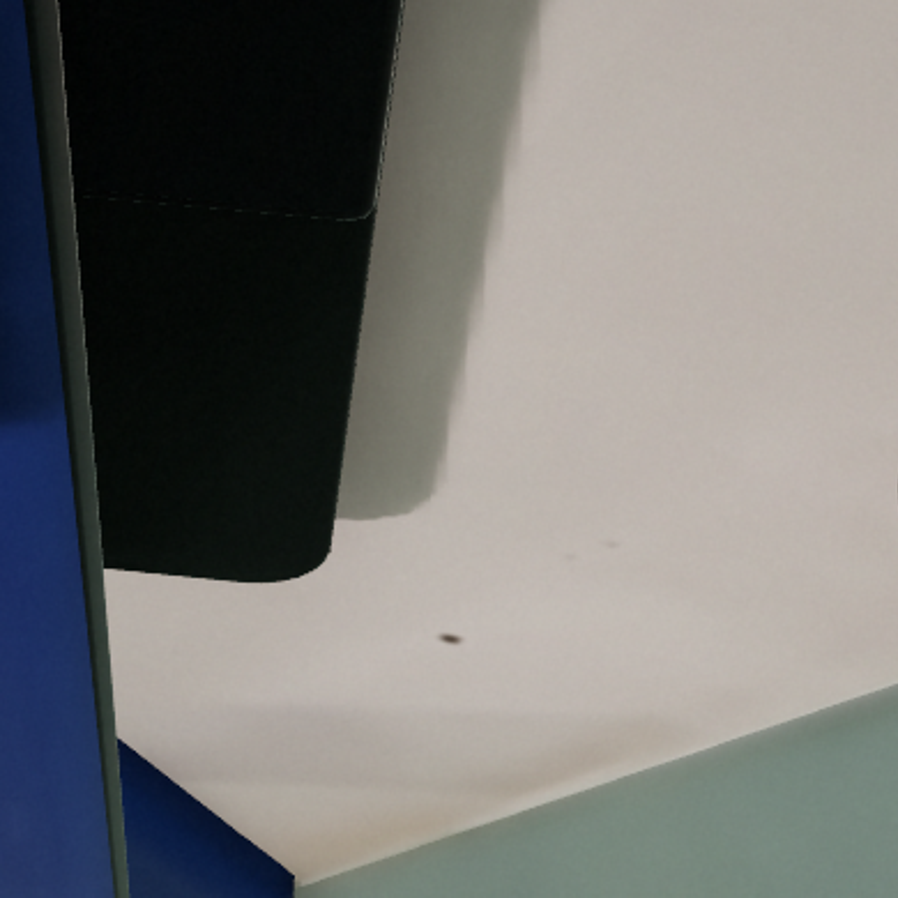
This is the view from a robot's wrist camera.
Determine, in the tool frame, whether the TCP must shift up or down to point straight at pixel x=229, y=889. down
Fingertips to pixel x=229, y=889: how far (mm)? 321 millimeters
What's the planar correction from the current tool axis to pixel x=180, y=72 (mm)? left: 3 millimeters, then down: 20 millimeters
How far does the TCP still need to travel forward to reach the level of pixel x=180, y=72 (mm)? 79 millimeters
